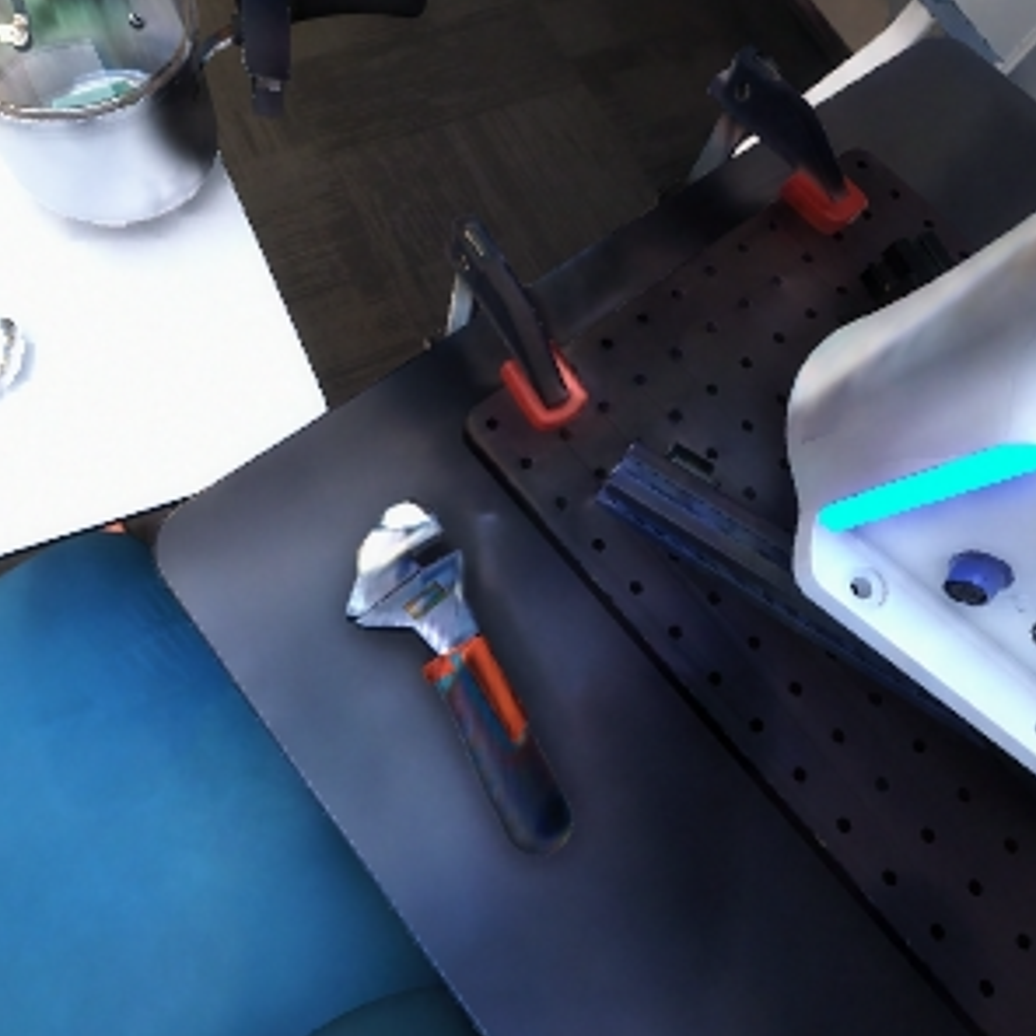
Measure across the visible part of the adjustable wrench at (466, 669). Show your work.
Physical size ≈ 14.4 cm
Endpoints: (367, 533), (573, 817)
Apparent size = √((573 − 367)² + (817 − 533)²) = 351 px
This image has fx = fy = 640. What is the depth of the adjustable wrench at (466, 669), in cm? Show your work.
Depth = focal length × physical size / apparent size = 640 × 14.4 / 351 = 26.3 cm
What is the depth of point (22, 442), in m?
0.439
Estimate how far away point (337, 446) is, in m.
0.308
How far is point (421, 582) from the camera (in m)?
0.276
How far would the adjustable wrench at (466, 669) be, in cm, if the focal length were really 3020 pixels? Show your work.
Depth = focal length × physical size / apparent size = 3020 × 14.4 / 351 = 123.9 cm
